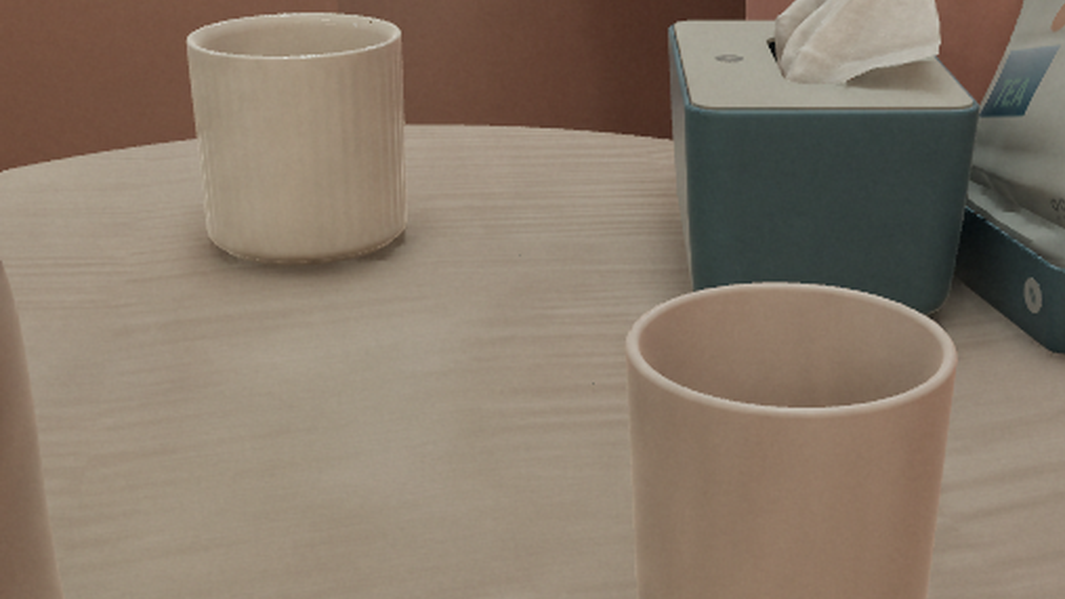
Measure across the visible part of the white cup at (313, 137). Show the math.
Actual size ≈ 8.8 cm
Endpoints: (197, 145), (405, 132)
Apparent size = √((405 - 197)² + (145 - 132)²) = 208 px
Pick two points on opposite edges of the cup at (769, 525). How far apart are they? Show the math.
Actual size ≈ 6.9 cm
Endpoints: (632, 525), (936, 525)
Apparent size = 936 - 632 = 304 px
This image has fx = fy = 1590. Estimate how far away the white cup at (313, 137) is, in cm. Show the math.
Distance from the camera = focal length · actual size / apparent size = 1590 · 8.8 / 208 = 67.3 cm
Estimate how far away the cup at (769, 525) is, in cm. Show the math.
Distance from the camera = focal length · actual size / apparent size = 1590 · 6.9 / 304 = 36.1 cm
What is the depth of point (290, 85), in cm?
65.6
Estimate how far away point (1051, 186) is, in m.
0.619
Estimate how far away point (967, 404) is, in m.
0.567
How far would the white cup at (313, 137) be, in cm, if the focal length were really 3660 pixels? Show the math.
Distance from the camera = focal length · actual size / apparent size = 3660 · 8.8 / 208 = 154.8 cm
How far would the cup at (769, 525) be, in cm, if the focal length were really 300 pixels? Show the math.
Distance from the camera = focal length · actual size / apparent size = 300 · 6.9 / 304 = 6.8 cm
